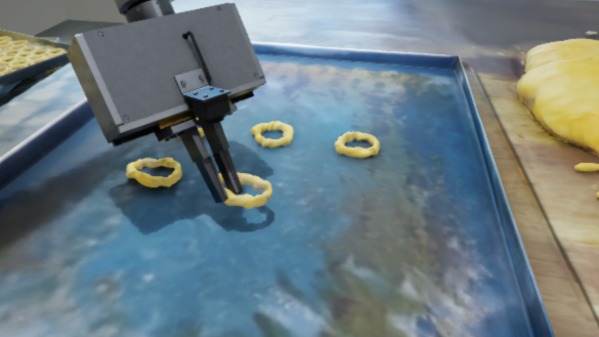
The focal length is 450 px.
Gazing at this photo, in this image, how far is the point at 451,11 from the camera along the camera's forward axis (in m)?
1.14

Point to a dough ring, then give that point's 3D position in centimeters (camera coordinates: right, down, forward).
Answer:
(264, 185), at (-3.4, 1.7, 43.6)

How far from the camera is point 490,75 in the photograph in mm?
790

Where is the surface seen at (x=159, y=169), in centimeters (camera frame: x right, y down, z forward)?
(-16.3, 0.1, 52.1)

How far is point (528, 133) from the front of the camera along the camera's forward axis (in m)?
0.62

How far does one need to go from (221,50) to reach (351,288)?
0.791ft

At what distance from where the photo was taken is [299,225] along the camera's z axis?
17.48 inches

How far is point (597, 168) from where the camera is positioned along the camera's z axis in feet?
1.76

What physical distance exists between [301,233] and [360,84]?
37.5 cm

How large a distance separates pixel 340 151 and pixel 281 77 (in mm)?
257

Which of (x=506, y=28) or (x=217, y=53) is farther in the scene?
(x=506, y=28)

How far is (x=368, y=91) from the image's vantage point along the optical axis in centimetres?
71.5

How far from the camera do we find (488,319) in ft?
1.17

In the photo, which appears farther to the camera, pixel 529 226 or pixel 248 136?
pixel 248 136

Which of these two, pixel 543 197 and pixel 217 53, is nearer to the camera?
pixel 217 53

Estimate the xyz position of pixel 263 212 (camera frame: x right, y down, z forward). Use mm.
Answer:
(-37, 45, 460)

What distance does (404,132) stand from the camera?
1.987 feet

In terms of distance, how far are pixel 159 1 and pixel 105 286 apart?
0.25 metres
